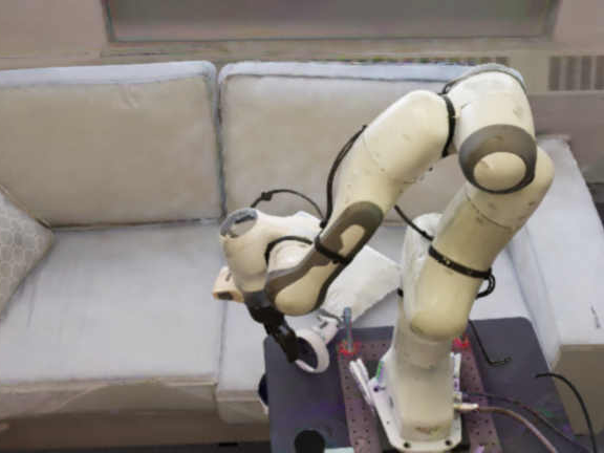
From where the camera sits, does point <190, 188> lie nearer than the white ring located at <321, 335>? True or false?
False
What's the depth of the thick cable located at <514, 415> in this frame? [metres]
1.53
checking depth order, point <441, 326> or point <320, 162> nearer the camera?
point <441, 326>
